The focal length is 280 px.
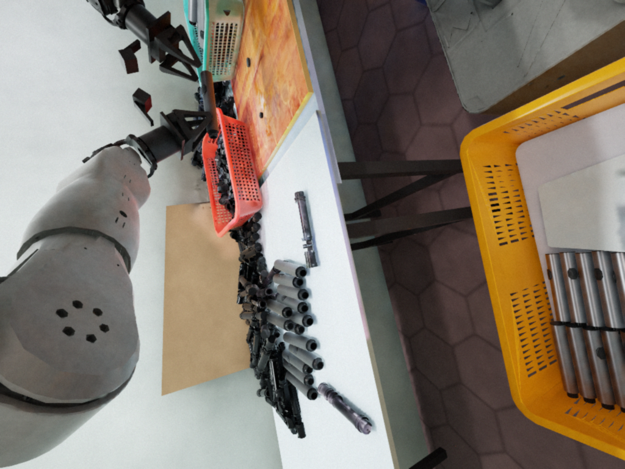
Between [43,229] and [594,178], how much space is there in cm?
83.8

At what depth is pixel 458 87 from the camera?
697 millimetres

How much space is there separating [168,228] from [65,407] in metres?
0.94

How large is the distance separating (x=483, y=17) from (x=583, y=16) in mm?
198

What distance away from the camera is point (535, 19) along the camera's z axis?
54.5 centimetres

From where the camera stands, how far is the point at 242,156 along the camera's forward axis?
2.647 ft

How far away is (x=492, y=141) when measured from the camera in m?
0.62

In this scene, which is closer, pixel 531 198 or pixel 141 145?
pixel 141 145

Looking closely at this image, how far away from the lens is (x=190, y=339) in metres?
0.99

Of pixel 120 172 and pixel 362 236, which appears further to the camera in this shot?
pixel 362 236

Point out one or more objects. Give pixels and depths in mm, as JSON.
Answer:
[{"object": "green basket", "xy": [212, 16], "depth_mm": 696}, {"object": "black plastic tube", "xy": [268, 351], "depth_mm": 738}, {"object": "yellow crate", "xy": [508, 261], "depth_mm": 615}, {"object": "red basket", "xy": [208, 151], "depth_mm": 981}, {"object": "cylinders", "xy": [598, 370], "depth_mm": 530}]

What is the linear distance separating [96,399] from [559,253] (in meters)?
0.77

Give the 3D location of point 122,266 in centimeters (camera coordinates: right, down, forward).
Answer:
(-19.3, 3.3, 28.7)

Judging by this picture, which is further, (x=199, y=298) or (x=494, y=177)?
(x=199, y=298)

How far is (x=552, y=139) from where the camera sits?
1.929ft

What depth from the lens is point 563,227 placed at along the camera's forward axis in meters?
0.57

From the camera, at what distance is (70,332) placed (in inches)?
7.86

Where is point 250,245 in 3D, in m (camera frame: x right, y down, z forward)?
(-0.198, 0.036, 0.906)
